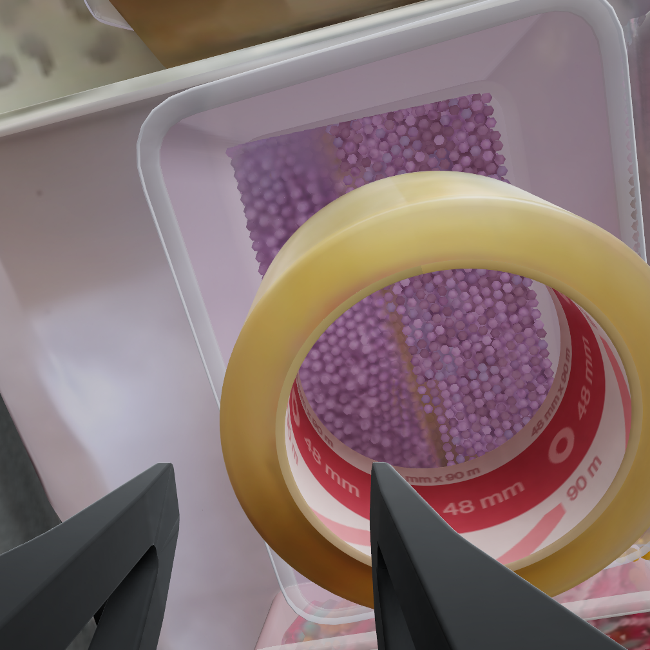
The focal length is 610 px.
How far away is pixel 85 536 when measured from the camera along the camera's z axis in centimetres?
7.5

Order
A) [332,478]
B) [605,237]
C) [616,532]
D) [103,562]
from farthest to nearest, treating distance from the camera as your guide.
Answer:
[332,478]
[616,532]
[605,237]
[103,562]

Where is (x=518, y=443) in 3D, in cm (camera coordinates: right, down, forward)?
(5.6, 3.4, 17.8)

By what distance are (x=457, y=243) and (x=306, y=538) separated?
0.248ft

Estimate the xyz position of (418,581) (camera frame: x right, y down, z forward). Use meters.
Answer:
(0.010, 0.027, 0.065)

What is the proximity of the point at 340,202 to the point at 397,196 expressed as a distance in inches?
1.05

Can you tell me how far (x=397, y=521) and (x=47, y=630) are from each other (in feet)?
0.14

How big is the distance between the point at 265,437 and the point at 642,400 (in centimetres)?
8.0

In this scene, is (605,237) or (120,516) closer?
(120,516)

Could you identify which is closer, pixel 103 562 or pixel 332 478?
pixel 103 562

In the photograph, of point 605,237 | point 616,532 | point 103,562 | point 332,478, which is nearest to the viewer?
point 103,562

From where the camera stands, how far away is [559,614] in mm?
57

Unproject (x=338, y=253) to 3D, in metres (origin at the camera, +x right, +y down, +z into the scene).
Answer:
(0.003, -0.014, 0.119)

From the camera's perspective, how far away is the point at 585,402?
0.15 metres

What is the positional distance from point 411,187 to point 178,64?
9.1cm

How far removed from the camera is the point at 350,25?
0.504ft

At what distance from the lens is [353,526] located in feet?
0.50

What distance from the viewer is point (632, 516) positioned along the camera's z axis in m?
0.14

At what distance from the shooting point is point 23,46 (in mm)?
194

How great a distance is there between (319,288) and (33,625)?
0.08 meters

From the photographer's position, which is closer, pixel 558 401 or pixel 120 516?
pixel 120 516

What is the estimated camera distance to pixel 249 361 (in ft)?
0.42

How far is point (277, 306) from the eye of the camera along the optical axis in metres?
0.12
